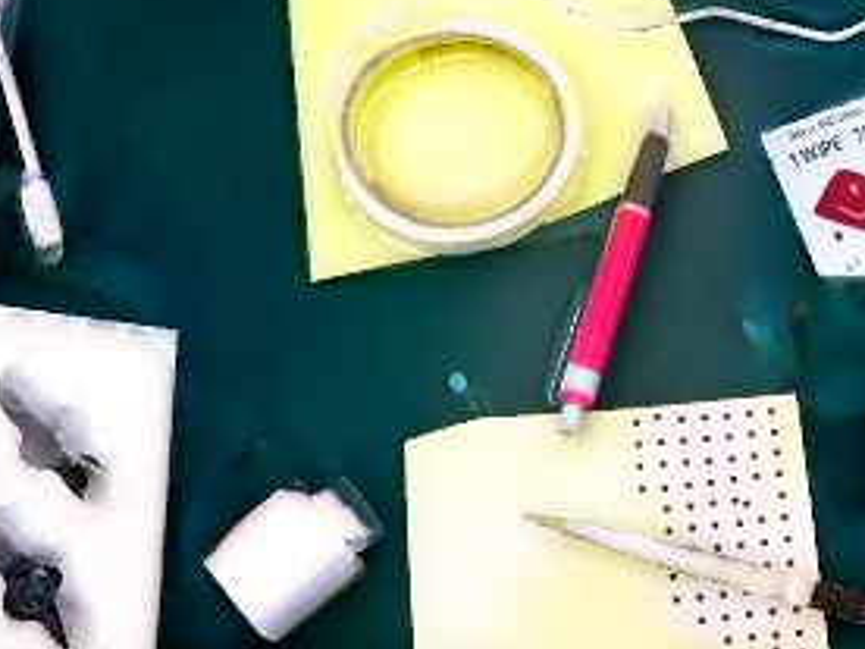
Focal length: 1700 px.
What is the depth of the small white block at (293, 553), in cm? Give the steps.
Physical size ≈ 5.4 cm
Opposite edges: (233, 601), (363, 499)
Size in pixels = √((363 - 233)² + (601 - 499)²) = 165 px
Depth = focal length · physical size / size in pixels = 1700 · 5.4 / 165 = 55.6 cm
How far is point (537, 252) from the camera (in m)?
0.66
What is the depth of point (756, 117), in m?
0.68
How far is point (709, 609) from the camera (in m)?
0.60
